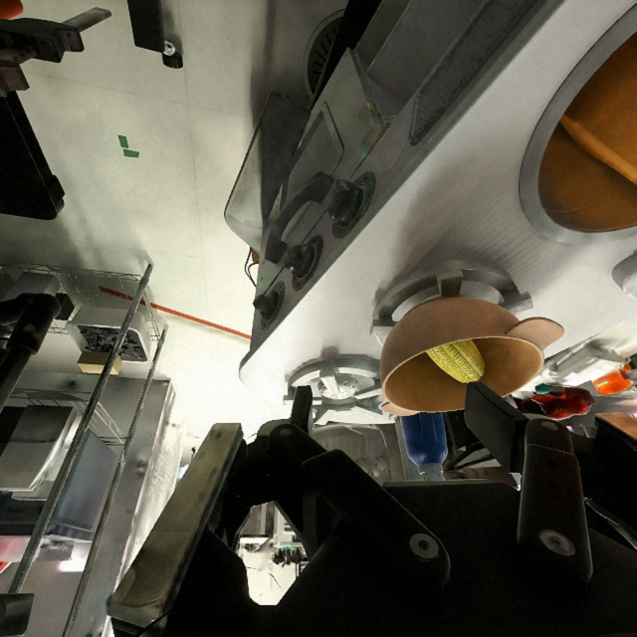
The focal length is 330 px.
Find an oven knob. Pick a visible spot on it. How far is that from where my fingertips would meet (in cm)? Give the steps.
Where the fingertips would meet: pixel (385, 393), depth ≈ 16.6 cm
Oven knob: pixel (343, 194), depth ≈ 27.0 cm
Ahead = object depth - fingertip depth = 27.0 - 16.6 = 10.4 cm
Right of the fingertips ≈ -1.3 cm
Down from the fingertips ≈ -13.8 cm
Straight-line distance = sqrt(ahead^2 + right^2 + down^2) = sqrt(10.4^2 + (-1.3)^2 + (-13.8)^2) = 17.3 cm
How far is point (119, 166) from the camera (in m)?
1.108
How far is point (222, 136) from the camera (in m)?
1.040
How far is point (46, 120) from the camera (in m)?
0.992
